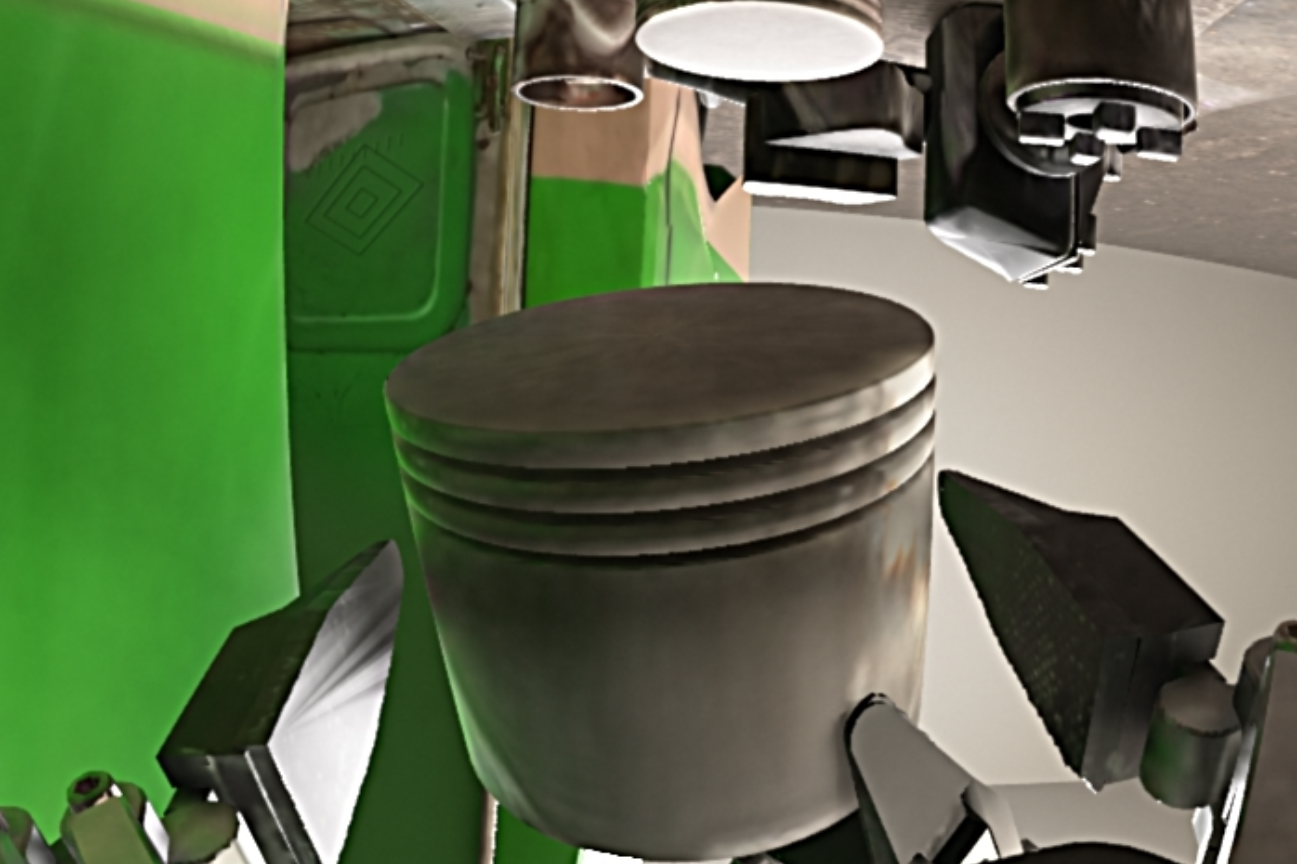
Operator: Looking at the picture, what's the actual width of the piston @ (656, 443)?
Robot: It measures about 6.6 centimeters.
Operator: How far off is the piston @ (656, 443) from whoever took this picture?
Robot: It's 8.8 centimeters away.
